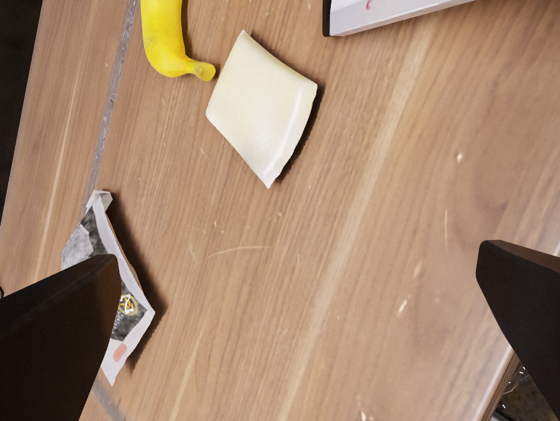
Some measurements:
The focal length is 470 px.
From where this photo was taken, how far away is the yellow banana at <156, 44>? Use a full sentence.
The camera sees the yellow banana at <156, 44> at a depth of 0.409 metres.
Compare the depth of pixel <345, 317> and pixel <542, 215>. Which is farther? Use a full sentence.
Comparing pixel <542, 215> and pixel <345, 317>, the more distant object is pixel <345, 317>.
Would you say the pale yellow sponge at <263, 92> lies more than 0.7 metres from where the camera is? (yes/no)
No.
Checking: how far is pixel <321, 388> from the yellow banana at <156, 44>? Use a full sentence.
Taking depth into account, pixel <321, 388> and the yellow banana at <156, 44> are 0.313 metres apart.
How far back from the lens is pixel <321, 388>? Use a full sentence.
The distance between the lens and pixel <321, 388> is 0.315 metres.
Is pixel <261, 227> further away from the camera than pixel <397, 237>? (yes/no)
Yes.
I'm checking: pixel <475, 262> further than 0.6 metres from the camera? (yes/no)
No.
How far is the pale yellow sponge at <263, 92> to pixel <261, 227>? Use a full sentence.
The pale yellow sponge at <263, 92> and pixel <261, 227> sit about 0.100 metres from each other.
